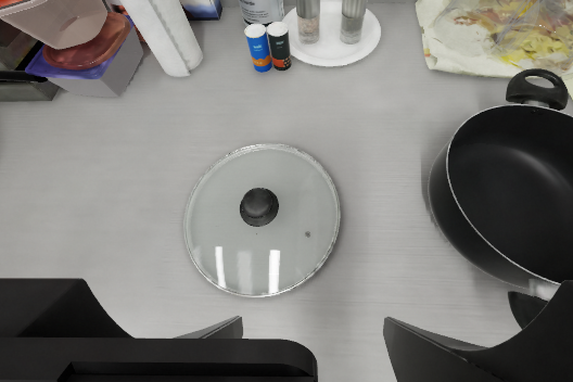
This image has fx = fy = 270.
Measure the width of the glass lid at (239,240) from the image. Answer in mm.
243 mm.
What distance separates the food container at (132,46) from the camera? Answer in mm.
583 mm.
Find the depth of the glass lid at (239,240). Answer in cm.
39.6 cm.
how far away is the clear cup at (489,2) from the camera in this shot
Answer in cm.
48.8 cm.
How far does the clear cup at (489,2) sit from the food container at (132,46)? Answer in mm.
700 mm.
